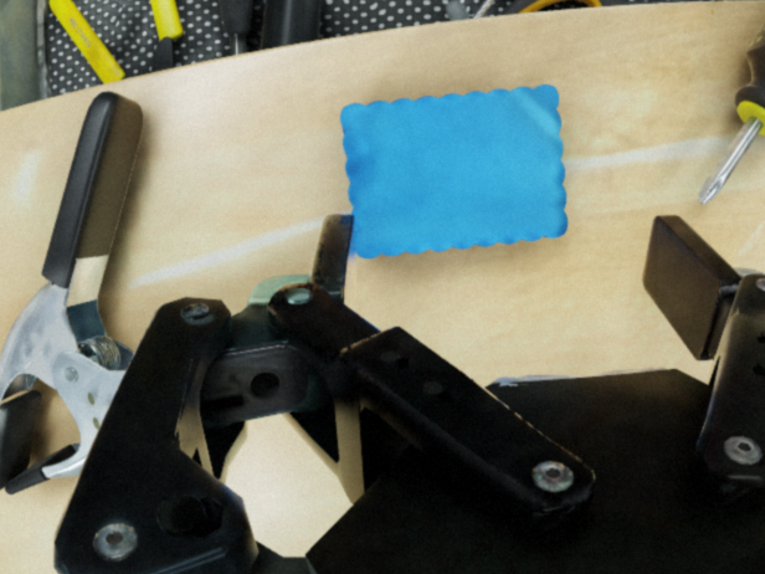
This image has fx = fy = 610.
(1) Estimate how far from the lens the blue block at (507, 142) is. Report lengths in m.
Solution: 0.176 m
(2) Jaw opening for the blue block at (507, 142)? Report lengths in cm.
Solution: 6.1 cm
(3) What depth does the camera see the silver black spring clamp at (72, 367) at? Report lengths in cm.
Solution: 16.7 cm
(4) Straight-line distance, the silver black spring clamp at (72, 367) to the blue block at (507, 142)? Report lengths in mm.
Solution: 156 mm
